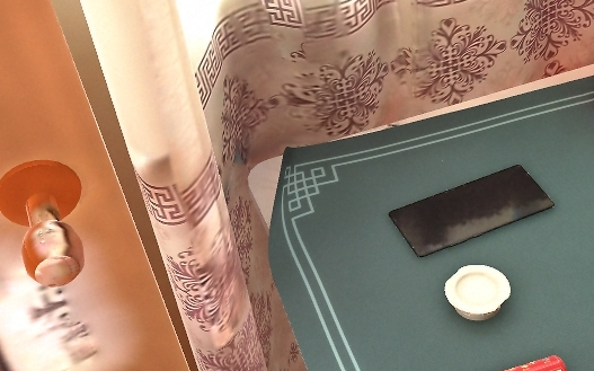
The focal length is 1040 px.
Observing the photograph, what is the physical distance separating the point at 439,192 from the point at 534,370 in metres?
0.30

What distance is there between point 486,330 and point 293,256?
237 millimetres

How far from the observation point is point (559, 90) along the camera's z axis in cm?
135.1

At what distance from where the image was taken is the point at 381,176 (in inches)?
49.82

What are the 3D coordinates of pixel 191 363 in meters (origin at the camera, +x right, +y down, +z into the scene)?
(-0.186, 0.313, 1.838)

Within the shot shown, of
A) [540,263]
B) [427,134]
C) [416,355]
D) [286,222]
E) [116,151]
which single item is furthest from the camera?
[116,151]

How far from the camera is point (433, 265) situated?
3.775 ft

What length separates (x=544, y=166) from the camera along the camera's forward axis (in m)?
1.25

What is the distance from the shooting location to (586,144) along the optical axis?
1271 millimetres

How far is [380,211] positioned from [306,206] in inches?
3.47

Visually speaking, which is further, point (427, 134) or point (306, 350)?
point (427, 134)

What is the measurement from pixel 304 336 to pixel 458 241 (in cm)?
21.0

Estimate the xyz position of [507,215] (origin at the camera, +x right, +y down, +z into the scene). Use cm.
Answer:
(24.2, 3.5, 119.1)

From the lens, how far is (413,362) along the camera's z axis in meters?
1.05

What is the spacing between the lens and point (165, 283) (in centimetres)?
168.6

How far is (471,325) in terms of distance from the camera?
108.3cm
